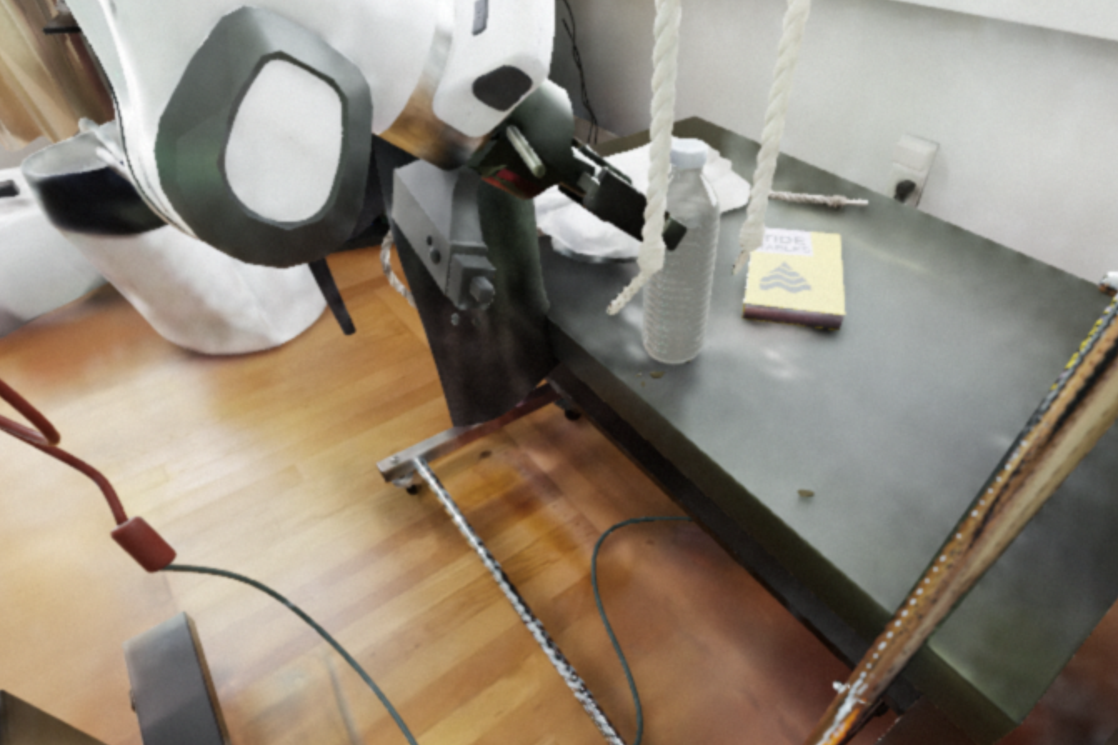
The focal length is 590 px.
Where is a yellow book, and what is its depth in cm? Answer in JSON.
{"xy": [805, 297], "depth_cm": 64.6}
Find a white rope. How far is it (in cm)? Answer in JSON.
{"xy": [652, 255], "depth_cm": 35.5}
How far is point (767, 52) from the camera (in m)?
1.32
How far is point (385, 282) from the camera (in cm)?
153.4
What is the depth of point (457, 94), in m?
0.32
